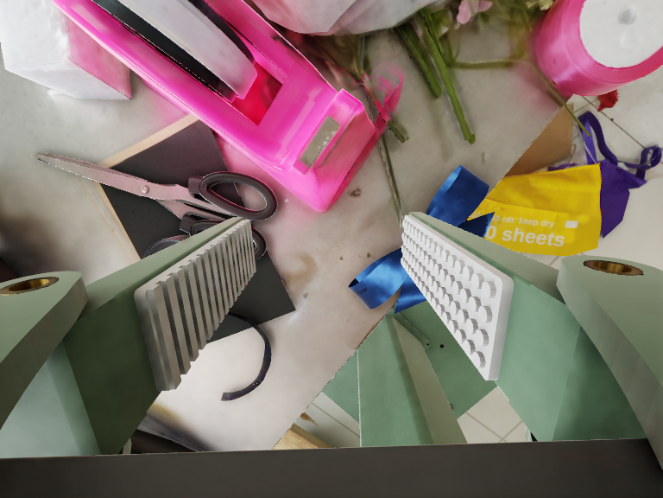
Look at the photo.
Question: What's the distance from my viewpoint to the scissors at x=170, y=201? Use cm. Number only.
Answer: 24.2

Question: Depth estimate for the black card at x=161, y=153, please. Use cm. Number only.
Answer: 23.7

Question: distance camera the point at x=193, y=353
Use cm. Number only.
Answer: 6.4

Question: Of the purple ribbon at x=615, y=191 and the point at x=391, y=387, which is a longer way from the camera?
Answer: purple ribbon at x=615, y=191

